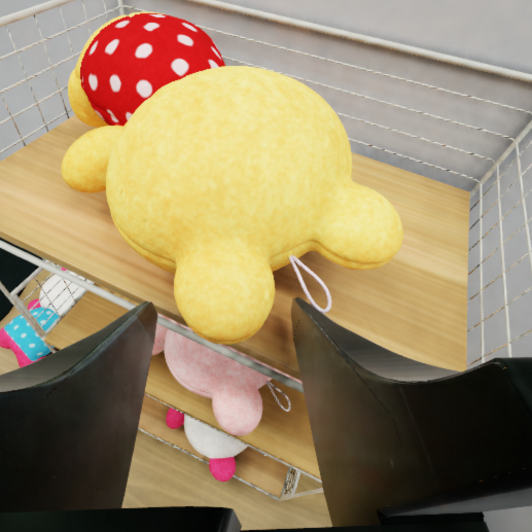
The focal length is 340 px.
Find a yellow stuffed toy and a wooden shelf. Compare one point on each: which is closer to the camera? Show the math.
Yellow stuffed toy: pixel (189, 185), depth ~ 11.1 cm
Wooden shelf: pixel (24, 193), depth ~ 19.6 cm
Compare the depths: 11.1 < 19.6
Closer to the camera: yellow stuffed toy
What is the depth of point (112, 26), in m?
0.173
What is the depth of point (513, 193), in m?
0.244
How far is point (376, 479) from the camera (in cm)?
6.7
